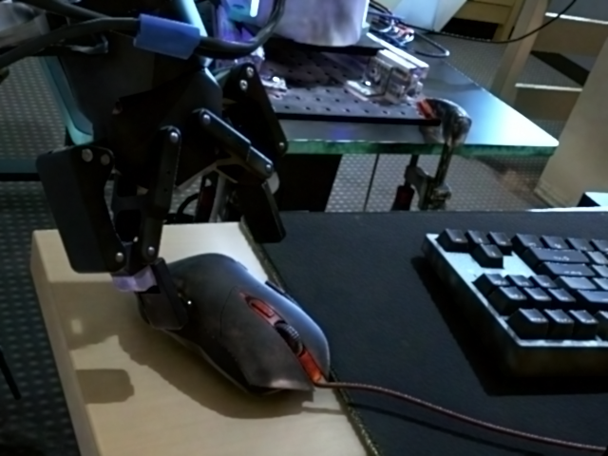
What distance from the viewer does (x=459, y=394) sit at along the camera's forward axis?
42.2cm

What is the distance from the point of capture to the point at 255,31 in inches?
31.57

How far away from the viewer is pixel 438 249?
1.704 ft

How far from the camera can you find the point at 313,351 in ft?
1.302

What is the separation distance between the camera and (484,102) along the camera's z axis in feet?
3.259

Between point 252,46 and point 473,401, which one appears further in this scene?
point 473,401

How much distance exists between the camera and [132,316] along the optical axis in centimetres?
41.5

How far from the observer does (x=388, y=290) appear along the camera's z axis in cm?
49.5

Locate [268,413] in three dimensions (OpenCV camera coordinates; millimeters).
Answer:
(-18, 96, 378)

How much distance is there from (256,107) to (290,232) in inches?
5.14

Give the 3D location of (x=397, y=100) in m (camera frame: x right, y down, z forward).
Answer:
(0.113, -0.154, 0.886)

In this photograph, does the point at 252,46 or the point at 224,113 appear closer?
the point at 252,46

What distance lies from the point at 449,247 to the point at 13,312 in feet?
3.986

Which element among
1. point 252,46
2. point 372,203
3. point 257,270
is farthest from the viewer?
point 372,203

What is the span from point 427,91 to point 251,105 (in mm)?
594

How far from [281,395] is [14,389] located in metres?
1.034

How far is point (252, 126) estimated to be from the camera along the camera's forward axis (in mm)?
439
